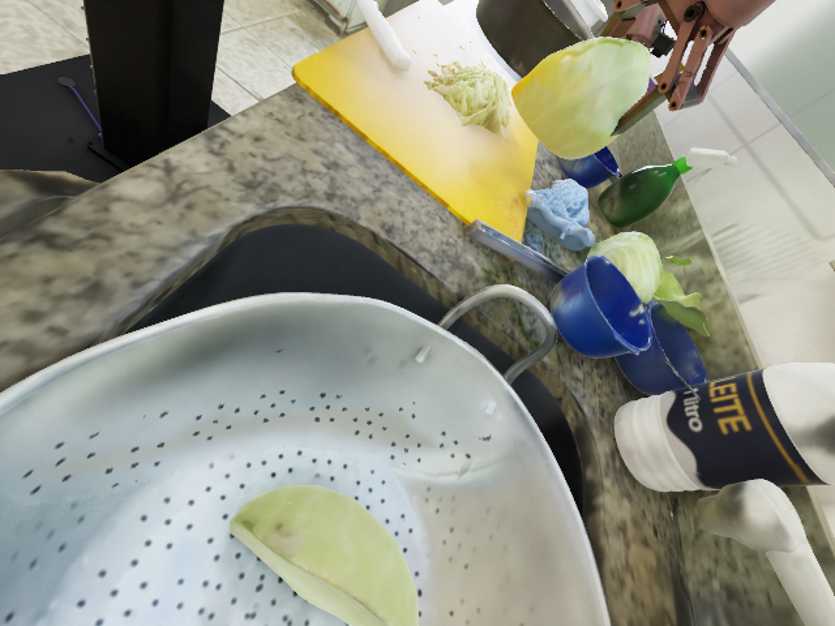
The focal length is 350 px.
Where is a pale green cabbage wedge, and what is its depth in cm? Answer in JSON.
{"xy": [598, 85], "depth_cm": 31.5}
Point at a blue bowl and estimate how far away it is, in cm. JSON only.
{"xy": [603, 321], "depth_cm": 32.9}
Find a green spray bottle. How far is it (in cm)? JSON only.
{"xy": [638, 197], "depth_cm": 58.6}
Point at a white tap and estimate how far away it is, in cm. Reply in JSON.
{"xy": [752, 505], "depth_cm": 19.0}
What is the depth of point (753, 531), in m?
0.187
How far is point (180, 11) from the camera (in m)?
0.527
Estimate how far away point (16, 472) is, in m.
0.158
